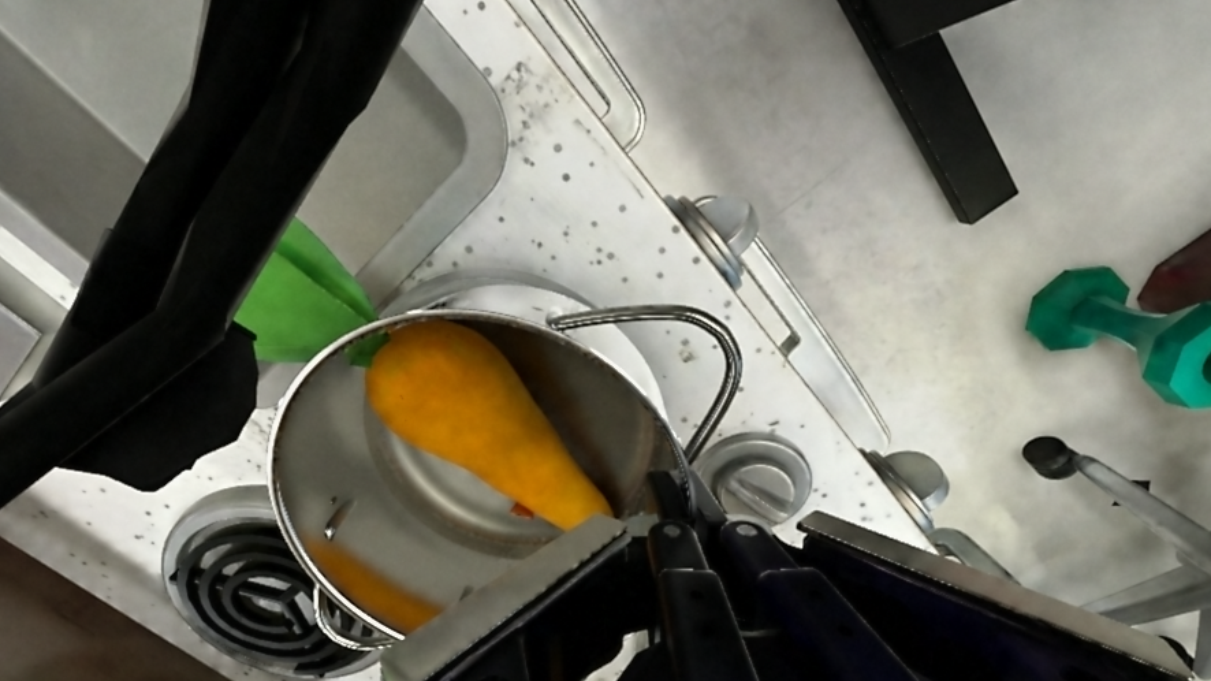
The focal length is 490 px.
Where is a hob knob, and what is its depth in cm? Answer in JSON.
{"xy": [744, 491], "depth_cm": 21.1}
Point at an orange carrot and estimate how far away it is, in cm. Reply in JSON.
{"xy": [495, 415], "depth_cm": 15.9}
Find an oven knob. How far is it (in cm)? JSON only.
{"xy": [737, 220], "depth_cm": 22.4}
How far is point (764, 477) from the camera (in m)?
0.216
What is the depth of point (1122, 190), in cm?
68.3
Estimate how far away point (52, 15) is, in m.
0.227
